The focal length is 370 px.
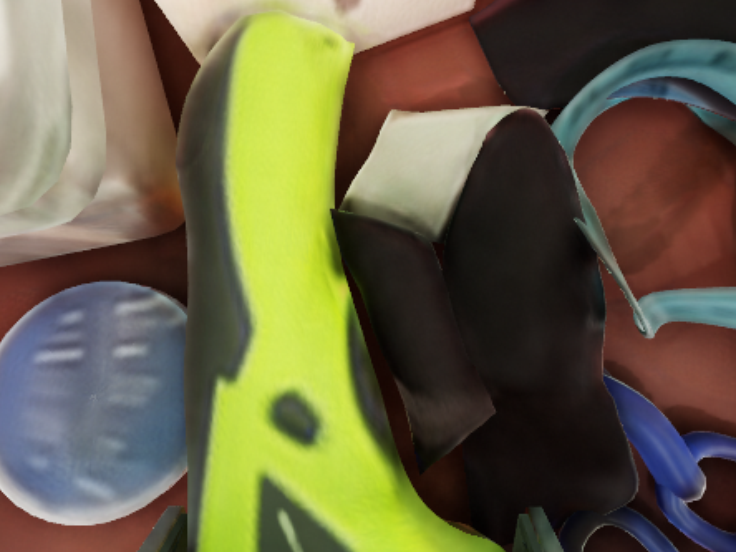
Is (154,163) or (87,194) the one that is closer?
(87,194)

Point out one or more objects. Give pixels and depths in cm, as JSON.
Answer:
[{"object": "black scrap", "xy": [509, 305], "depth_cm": 9.5}, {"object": "lime green electric cutter", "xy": [335, 491], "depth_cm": 8.3}, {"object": "round blue case", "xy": [68, 418], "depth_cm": 11.8}]

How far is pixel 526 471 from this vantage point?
0.11 m

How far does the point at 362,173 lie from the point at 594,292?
0.249 feet

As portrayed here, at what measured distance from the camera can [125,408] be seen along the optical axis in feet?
0.39

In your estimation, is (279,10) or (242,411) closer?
(242,411)

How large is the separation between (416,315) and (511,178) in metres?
0.04

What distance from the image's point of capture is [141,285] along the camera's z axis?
124mm

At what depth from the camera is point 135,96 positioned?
0.370 ft

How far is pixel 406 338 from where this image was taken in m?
0.10

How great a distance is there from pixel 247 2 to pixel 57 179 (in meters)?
0.07

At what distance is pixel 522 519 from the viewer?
0.296 feet

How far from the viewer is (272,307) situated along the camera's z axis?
9.0 cm

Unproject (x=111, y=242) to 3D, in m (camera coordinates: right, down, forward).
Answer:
(-0.085, -0.011, 0.128)

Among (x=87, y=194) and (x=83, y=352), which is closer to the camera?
(x=87, y=194)

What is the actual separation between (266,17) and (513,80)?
0.280ft

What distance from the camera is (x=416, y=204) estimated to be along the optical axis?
0.342 ft

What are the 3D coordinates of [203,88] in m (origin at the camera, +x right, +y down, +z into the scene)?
(-0.044, -0.050, 0.100)
